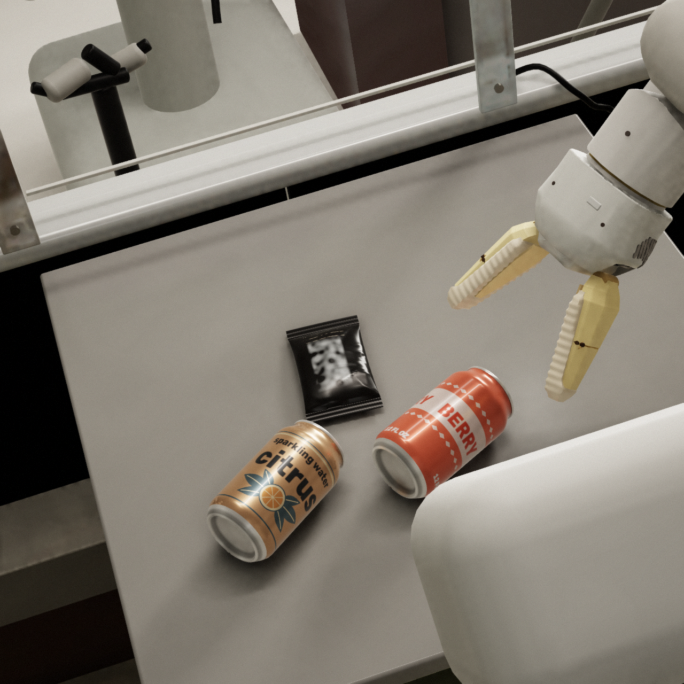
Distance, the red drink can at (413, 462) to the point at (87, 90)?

1.22 m

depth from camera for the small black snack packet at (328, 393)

1.37 m

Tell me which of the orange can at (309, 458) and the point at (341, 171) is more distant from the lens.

the point at (341, 171)

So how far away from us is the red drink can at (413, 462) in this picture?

1.24 m

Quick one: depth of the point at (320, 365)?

1.39 m

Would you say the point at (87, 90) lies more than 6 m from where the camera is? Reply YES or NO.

NO

